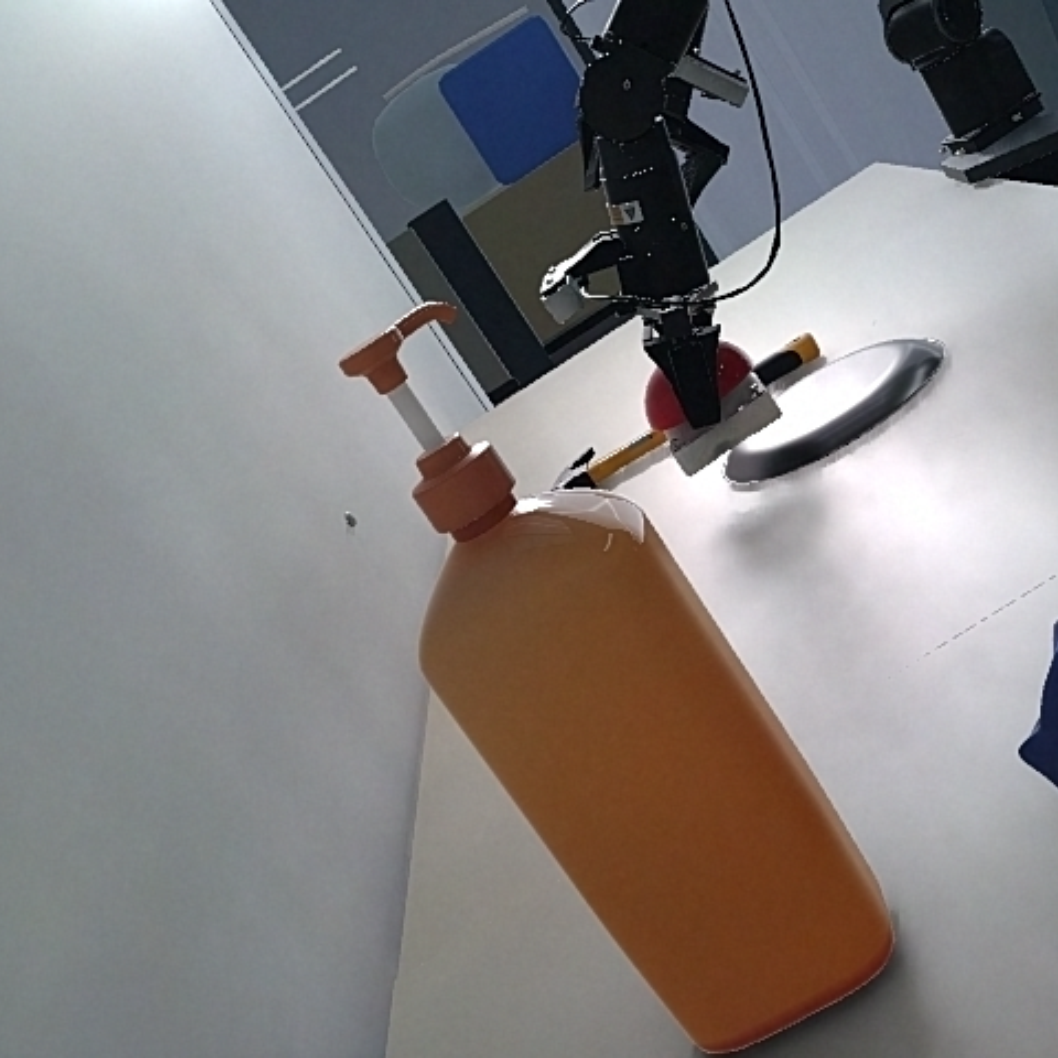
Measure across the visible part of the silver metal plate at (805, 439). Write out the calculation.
True span ≈ 19.7 cm
Edges: (723, 470), (943, 343)
Apparent span = √((943 − 723)² + (470 − 343)²) = 254 px
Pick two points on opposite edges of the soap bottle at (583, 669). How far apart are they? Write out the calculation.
True span ≈ 29.2 cm
Edges: (365, 341), (813, 1013)
Apparent span = √((813 − 365)² + (1013 − 341)²) = 808 px
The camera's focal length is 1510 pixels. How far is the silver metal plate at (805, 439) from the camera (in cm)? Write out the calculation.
Distance from the camera = focal length × true span / apparent span = 1510 × 19.7 / 254 = 117.1 cm
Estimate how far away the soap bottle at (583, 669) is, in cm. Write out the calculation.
Distance from the camera = focal length × true span / apparent span = 1510 × 29.2 / 808 = 54.6 cm
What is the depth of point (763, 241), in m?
2.056
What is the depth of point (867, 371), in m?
1.174
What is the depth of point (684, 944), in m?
0.551
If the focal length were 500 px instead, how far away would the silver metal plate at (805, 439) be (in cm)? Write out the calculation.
Distance from the camera = focal length × true span / apparent span = 500 × 19.7 / 254 = 38.8 cm
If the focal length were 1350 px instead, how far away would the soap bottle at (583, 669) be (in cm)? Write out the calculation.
Distance from the camera = focal length × true span / apparent span = 1350 × 29.2 / 808 = 48.8 cm
